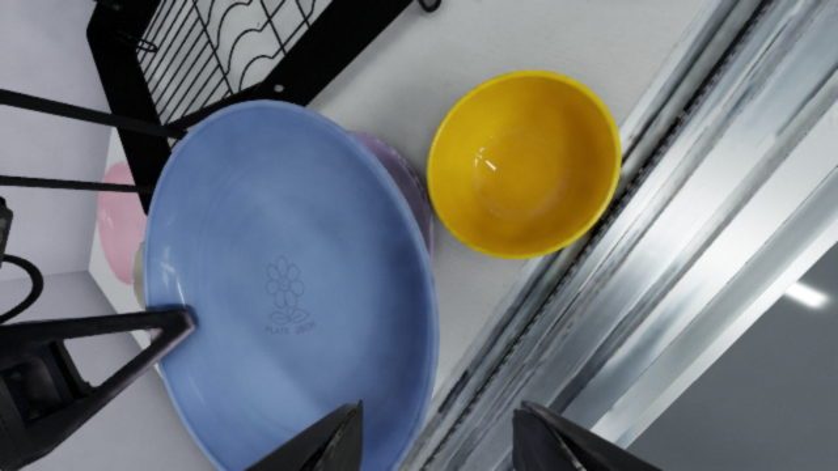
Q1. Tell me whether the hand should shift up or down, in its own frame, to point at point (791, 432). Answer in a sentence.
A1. In the end effector's frame, the vertical direction toward point (791, 432) is down.

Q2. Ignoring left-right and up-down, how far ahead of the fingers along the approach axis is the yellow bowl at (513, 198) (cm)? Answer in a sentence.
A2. Looking down the gripper's axis, the fingertips are behind the yellow bowl at (513, 198) by 17.0 cm.

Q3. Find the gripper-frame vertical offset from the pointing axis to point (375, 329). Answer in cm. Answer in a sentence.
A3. The up/down offset of point (375, 329) from the tool axis, in the tool frame, is 1.0 cm down.

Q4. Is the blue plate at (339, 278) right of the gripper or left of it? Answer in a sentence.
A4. In the photo, the blue plate at (339, 278) is found to the left of the gripper.

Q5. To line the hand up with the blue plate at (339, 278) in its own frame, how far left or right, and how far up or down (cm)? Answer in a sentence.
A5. The sideways and vertical offset from the gripper's axis to the blue plate at (339, 278) is 4.5 cm left and 1.3 cm up.

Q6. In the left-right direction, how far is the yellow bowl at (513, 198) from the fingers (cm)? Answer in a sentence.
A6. To be in line with the yellow bowl at (513, 198), the fingertips should slide 7.0 cm right.

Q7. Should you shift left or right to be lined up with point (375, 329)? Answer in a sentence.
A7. To center on point (375, 329), the arm must translate left.

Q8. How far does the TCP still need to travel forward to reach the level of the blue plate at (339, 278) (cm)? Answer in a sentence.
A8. Along the tool axis, the blue plate at (339, 278) sits beyond the tool tip by 9.1 cm.

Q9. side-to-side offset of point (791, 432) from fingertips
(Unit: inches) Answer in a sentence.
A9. The left-right offset of point (791, 432) with respect to the end effector is 8.6 in right.

